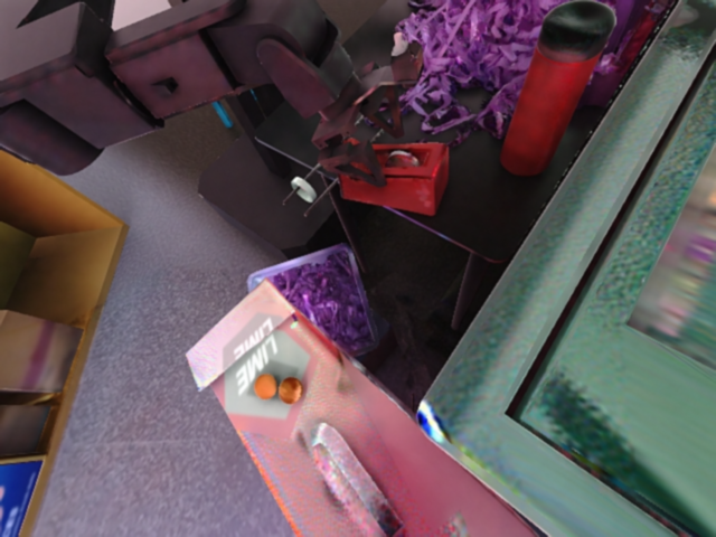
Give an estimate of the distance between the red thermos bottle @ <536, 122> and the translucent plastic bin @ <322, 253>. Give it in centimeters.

58.6 cm

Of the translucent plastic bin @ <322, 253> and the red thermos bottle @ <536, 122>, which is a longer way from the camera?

the translucent plastic bin

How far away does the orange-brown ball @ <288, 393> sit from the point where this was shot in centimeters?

26.3 cm

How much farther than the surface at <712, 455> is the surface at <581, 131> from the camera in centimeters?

29.6 cm

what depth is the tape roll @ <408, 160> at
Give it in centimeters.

40.0 cm

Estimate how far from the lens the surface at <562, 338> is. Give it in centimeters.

20.3 cm

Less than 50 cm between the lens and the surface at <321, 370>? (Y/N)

Y

